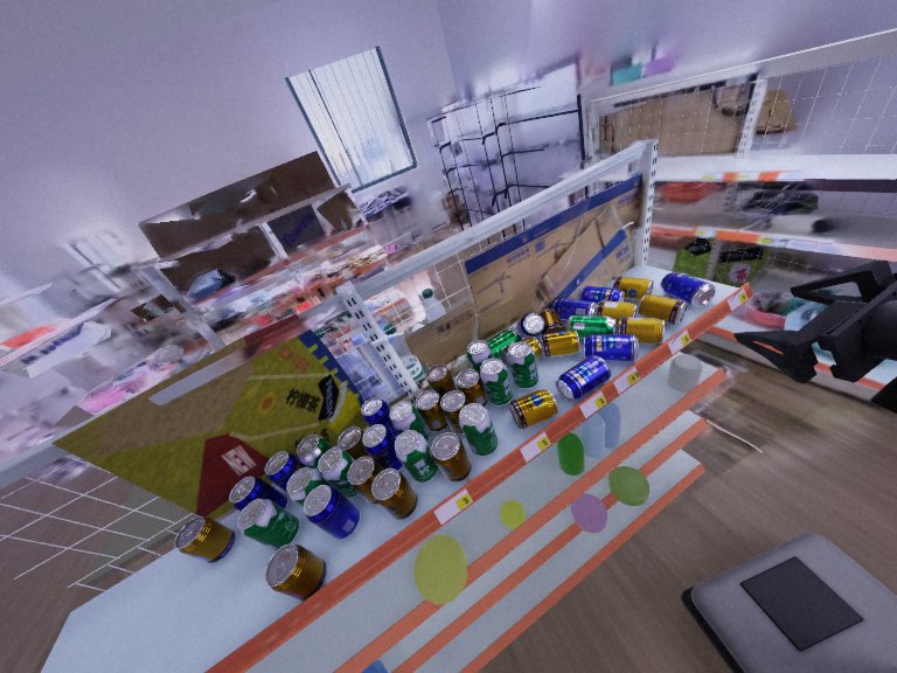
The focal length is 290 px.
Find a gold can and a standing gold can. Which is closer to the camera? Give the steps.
Gold can: pixel (528, 416), depth ≈ 61.7 cm
Standing gold can: pixel (290, 569), depth ≈ 48.6 cm
Comparison: 48.6 < 61.7
Answer: standing gold can
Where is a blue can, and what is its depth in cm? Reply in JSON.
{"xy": [680, 283], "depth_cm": 78.4}
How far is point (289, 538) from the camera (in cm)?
59.8
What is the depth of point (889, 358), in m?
0.274
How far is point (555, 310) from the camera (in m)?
0.878
